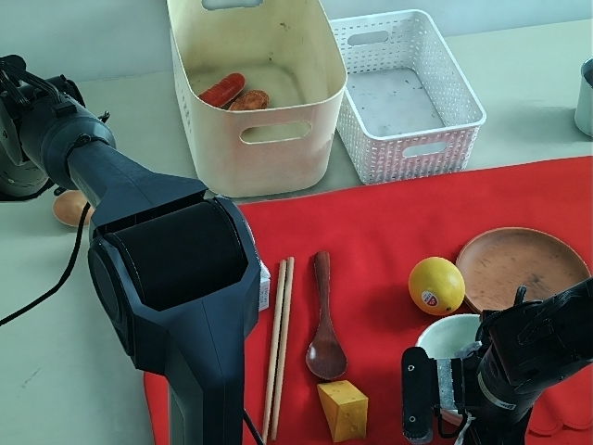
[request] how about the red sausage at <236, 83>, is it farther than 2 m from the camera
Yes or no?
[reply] no
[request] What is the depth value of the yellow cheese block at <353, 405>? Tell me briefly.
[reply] Roughly 1.25 m from the viewpoint.
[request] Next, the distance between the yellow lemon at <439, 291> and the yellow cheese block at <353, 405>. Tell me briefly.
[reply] The distance is about 0.17 m.
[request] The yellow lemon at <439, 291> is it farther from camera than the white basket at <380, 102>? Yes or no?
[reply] no
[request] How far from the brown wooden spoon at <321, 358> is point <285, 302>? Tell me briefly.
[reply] It comes to 0.08 m.
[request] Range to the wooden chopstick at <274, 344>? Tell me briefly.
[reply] Around 1.34 m.
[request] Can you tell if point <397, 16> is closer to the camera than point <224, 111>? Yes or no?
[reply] no
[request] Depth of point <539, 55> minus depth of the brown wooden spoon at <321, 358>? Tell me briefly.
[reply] About 0.37 m further away.
